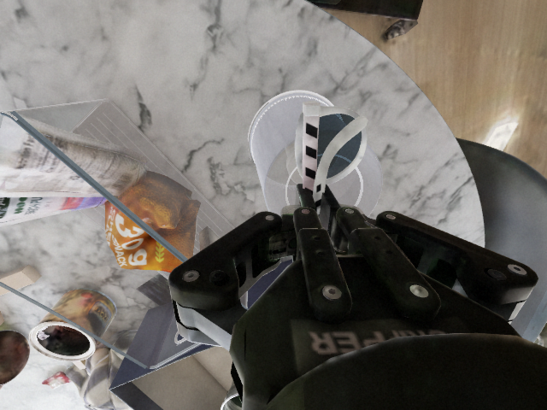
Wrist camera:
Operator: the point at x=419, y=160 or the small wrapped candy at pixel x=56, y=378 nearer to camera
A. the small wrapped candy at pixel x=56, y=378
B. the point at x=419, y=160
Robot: B
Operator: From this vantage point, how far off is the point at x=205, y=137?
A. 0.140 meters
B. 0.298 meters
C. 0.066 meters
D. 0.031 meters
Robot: B
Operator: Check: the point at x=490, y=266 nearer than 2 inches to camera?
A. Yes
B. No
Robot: B
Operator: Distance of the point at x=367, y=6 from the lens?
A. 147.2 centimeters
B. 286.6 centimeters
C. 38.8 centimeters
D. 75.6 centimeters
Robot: D
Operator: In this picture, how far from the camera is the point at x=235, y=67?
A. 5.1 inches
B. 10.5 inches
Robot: B
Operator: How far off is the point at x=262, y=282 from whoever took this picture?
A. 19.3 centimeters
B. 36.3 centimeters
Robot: B
